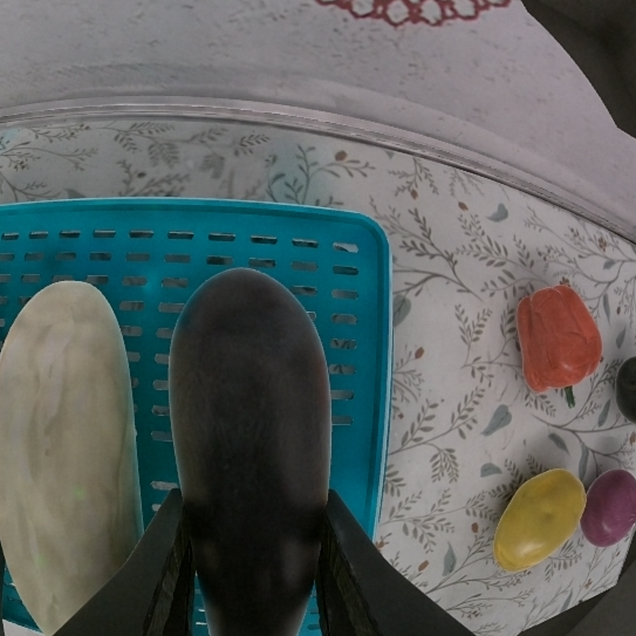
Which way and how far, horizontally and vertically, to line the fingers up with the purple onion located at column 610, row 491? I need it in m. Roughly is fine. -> right 0.30 m and down 0.13 m
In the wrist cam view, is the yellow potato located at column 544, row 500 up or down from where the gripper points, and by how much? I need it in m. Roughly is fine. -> down 0.11 m
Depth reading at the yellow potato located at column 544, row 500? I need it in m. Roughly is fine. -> 0.20 m
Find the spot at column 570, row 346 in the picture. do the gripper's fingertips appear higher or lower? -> lower
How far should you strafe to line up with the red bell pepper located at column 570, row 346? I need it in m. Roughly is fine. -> right 0.21 m
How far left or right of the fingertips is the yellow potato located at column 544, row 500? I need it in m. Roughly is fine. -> right 0.20 m
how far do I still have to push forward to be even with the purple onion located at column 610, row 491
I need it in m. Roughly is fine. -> 0.04 m
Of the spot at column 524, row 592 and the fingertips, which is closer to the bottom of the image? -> the spot at column 524, row 592
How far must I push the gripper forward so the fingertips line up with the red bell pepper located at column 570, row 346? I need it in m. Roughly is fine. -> 0.09 m
